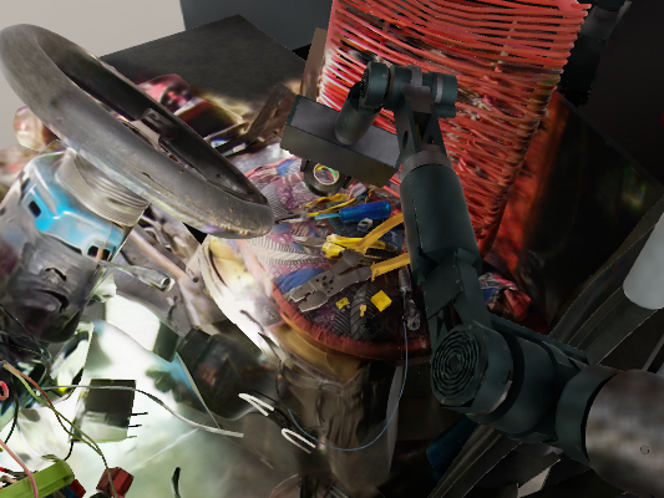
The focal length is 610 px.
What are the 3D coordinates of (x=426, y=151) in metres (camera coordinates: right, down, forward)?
(0.082, -0.084, 0.527)

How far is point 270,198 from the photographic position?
103.6 cm

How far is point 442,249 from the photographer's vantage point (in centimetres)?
44.7

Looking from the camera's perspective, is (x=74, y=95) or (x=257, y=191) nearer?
(x=74, y=95)

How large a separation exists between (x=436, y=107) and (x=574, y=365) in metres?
0.300

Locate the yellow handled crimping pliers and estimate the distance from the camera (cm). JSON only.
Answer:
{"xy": [330, 279], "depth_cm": 89.2}

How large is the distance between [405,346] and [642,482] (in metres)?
0.554

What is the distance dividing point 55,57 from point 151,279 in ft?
0.960

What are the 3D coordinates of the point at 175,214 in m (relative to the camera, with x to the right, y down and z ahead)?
(-0.145, -0.032, 0.563)

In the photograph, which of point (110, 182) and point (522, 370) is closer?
point (522, 370)

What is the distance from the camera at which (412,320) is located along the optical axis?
85.8 centimetres

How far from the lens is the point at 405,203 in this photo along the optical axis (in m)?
0.502

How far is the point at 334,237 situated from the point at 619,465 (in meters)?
0.661

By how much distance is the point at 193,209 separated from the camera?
1.818 ft

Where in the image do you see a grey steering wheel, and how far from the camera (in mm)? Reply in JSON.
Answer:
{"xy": [231, 203], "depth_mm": 587}

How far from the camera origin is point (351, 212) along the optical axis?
39.40 inches

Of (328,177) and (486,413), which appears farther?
(328,177)

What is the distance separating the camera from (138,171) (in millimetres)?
519

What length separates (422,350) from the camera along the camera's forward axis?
2.798ft
